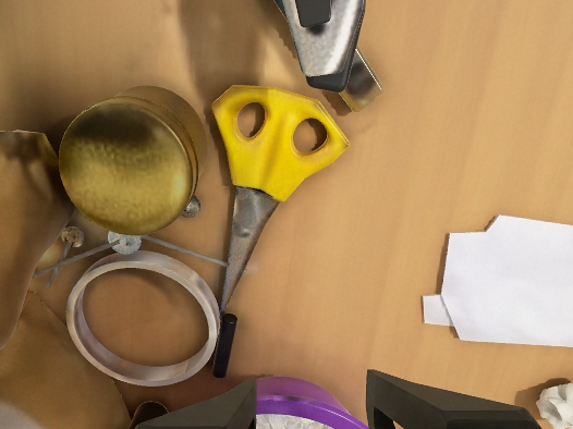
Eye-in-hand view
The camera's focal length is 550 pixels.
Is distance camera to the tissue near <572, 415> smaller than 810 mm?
Yes.
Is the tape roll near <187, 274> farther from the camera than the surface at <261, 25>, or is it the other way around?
The tape roll near <187, 274>.
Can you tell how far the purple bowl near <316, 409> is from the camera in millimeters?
306 mm.
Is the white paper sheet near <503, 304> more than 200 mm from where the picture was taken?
Yes.
